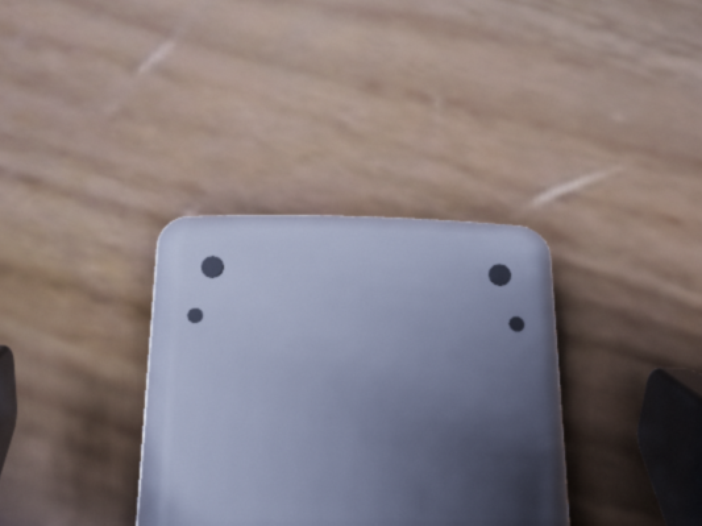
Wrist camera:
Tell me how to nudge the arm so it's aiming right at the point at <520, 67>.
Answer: 0.033 meters to the right, 0.032 meters up
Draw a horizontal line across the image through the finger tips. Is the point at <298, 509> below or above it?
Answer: below
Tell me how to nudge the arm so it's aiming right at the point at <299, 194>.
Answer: 0.003 meters to the left, 0.015 meters up
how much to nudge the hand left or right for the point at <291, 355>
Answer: 0.005 meters to the left
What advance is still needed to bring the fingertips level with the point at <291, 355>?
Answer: around 0.013 meters
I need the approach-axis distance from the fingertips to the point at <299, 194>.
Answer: around 0.036 meters
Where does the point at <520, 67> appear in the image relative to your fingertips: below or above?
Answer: above
